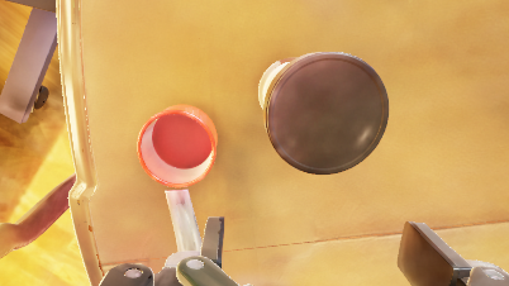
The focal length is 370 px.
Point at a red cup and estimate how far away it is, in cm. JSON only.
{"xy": [177, 136], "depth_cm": 27.0}
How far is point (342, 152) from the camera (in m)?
0.155
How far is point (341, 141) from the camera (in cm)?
15.3
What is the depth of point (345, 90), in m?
0.147
